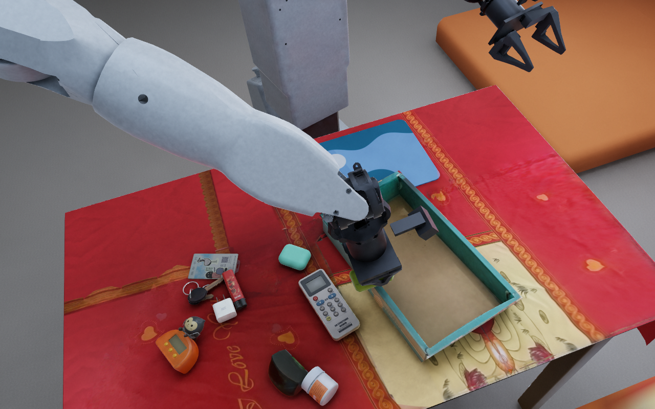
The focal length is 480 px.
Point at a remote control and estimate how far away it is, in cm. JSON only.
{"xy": [319, 285], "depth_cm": 86.5}
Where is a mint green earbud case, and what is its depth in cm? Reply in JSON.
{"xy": [286, 258], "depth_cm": 89.6}
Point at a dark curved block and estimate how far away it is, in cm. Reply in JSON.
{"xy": [282, 377], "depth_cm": 74.7}
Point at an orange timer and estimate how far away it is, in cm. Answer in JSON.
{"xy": [172, 341], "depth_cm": 79.6}
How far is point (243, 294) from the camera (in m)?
0.882
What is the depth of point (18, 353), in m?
1.642
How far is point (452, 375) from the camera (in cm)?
76.4
